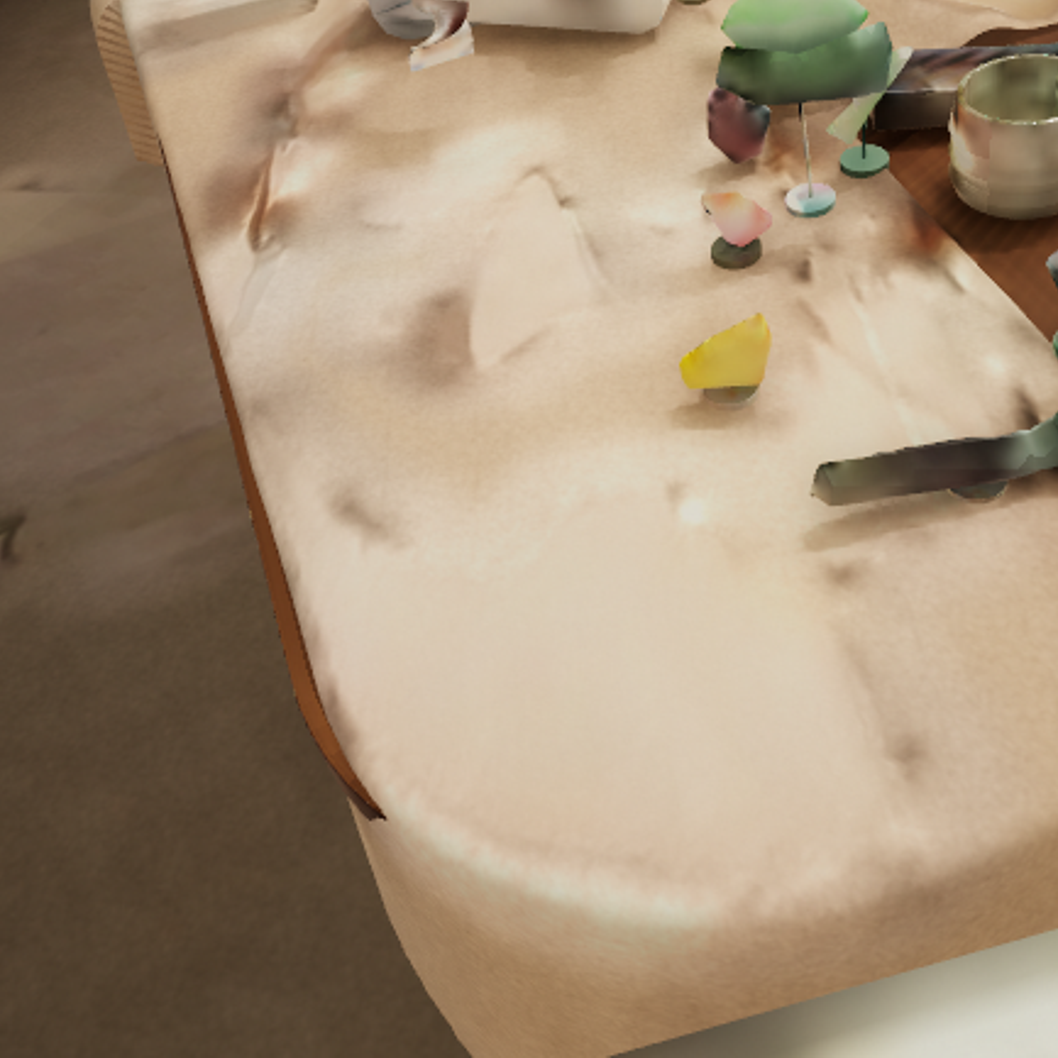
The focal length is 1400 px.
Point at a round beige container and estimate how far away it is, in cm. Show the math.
Pixel: (1007, 152)
Opposite edges: (1026, 54), (1026, 219)
Size in the image = 219 - 54 = 165 px
True size ≈ 8.0 cm
Depth = focal length · true size / size in the image = 1400 · 8.0 / 165 = 67.9 cm
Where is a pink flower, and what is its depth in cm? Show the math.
Pixel: (744, 221)
Opposite edges: (735, 191), (741, 268)
Size in the image = √((741 - 735)² + (268 - 191)²) = 77 px
True size ≈ 3.6 cm
Depth = focal length · true size / size in the image = 1400 · 3.6 / 77 = 65.5 cm
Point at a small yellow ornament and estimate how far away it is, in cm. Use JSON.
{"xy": [719, 375], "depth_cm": 56.8}
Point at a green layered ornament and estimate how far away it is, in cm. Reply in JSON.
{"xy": [814, 52], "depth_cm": 60.2}
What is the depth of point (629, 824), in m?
0.449
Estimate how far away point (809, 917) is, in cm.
42.2
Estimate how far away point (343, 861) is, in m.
1.361
